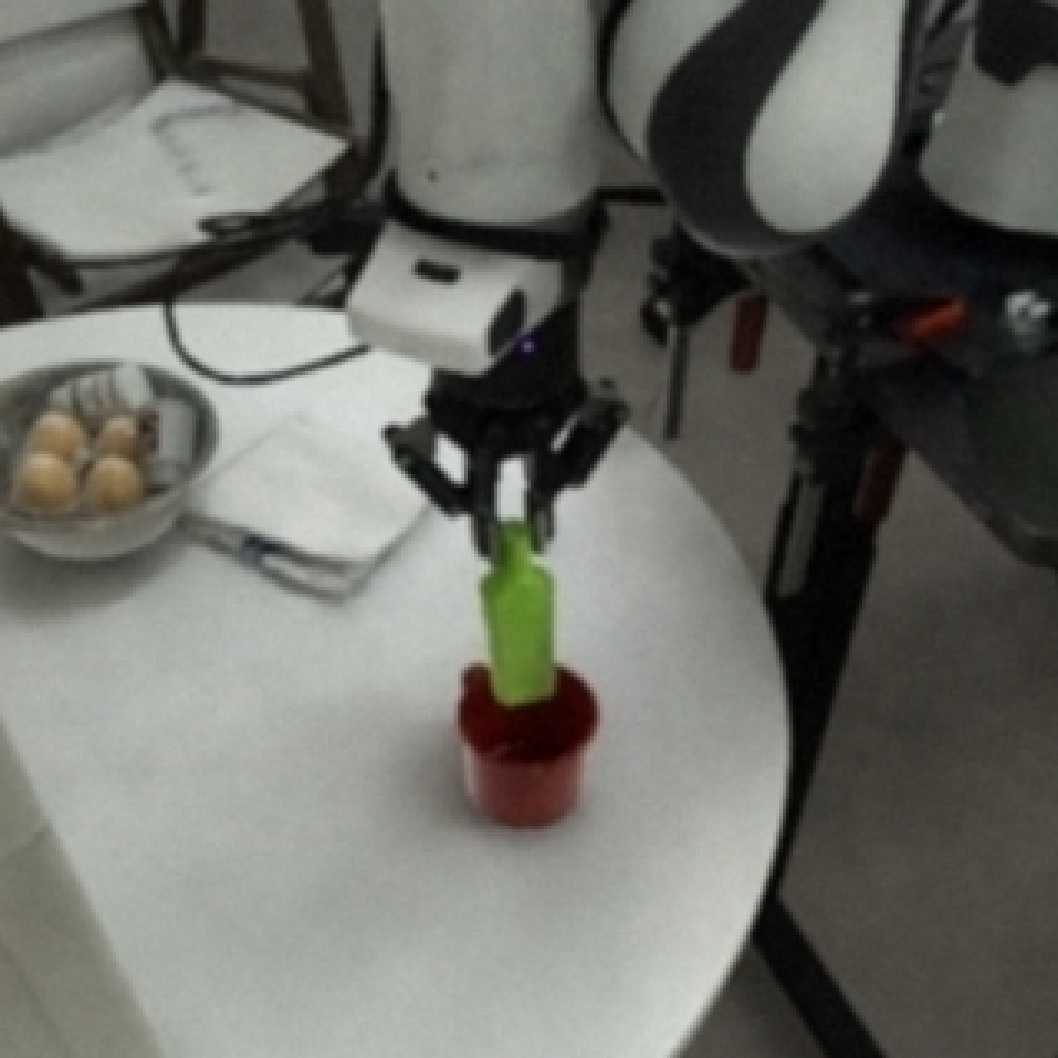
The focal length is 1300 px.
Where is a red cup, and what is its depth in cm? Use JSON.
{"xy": [548, 737], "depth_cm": 90.3}
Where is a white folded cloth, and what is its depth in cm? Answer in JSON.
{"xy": [306, 502], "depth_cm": 101.8}
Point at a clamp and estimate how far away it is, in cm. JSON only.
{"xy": [844, 429], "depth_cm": 89.6}
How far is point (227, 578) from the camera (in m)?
0.99
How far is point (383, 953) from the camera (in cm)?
79.6
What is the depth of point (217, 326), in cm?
119.5
